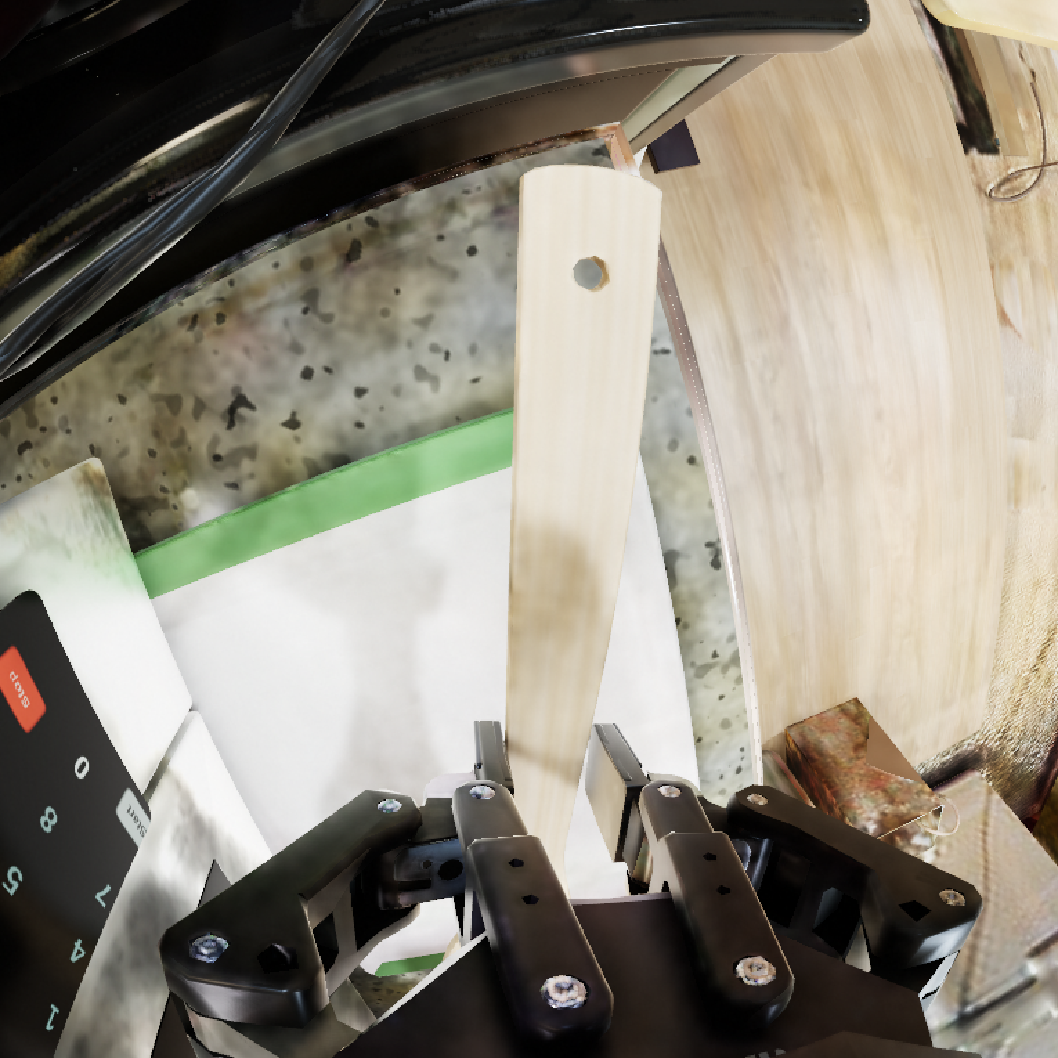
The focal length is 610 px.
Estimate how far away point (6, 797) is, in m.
0.107
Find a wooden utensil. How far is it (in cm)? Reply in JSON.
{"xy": [592, 480], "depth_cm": 12.3}
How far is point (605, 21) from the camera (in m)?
0.089
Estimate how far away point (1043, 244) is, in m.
0.837
